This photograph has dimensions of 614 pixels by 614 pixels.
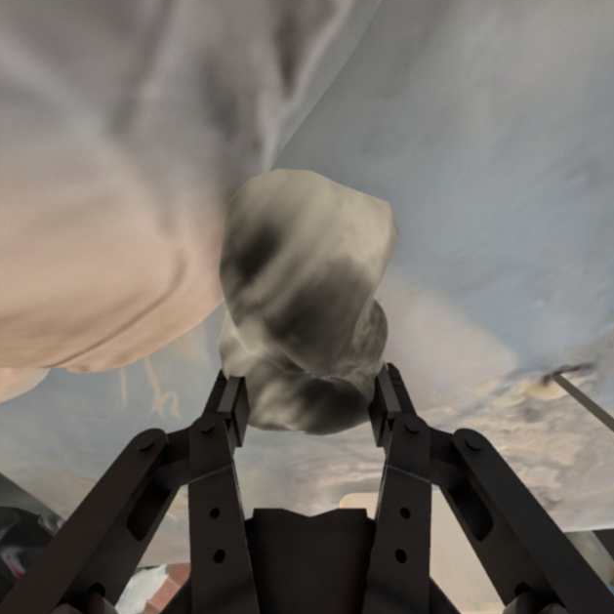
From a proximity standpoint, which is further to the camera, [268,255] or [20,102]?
[268,255]

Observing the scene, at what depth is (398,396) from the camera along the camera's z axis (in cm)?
11.3

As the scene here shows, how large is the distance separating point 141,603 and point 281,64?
195.1cm

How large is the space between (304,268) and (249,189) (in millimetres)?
26

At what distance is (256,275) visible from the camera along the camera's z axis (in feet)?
0.263

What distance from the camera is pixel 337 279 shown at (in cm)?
8.4

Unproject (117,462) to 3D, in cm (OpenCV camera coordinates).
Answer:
(-5.8, 4.8, 8.5)

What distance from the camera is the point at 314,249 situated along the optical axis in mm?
77

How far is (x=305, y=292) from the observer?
8.0 centimetres

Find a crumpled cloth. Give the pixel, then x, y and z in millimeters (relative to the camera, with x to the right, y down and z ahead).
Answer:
(325,282), at (6, -7, 82)

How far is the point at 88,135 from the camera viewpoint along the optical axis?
48 millimetres

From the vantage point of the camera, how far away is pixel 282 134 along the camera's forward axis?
73mm

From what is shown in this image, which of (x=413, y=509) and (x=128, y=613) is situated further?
(x=128, y=613)

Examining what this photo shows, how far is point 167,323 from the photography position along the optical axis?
0.087 metres

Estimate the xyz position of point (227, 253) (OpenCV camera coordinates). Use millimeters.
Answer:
(-24, -16, 84)

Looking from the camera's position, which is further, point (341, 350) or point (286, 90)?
point (341, 350)

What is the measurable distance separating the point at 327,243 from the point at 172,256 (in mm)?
42

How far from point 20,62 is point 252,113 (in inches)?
1.71
